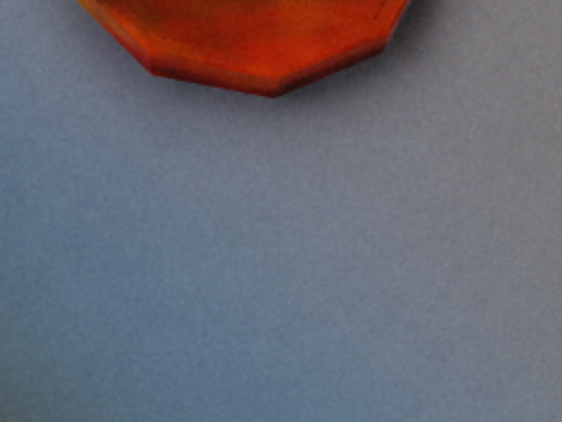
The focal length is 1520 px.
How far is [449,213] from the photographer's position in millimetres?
242

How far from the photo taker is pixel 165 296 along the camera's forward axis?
0.234 meters

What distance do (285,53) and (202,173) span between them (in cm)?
2.3

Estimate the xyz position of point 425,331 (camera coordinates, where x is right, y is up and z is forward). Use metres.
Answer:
(0.022, -0.019, 0.235)

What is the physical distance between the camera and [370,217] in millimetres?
241

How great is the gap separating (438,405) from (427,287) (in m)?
0.019

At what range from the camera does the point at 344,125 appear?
0.246 m

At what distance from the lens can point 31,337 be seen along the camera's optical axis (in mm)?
231

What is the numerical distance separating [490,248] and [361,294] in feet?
0.073

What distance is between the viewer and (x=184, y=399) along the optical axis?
9.03 inches

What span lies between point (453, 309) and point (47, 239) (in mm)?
64

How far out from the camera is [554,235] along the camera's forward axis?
24.2cm

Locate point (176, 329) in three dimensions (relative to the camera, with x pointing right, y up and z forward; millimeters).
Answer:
(-16, -18, 233)

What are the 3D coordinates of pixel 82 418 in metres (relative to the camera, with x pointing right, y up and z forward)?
(-0.029, -0.031, 0.227)

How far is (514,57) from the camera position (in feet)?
0.827

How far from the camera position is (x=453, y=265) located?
0.785 feet
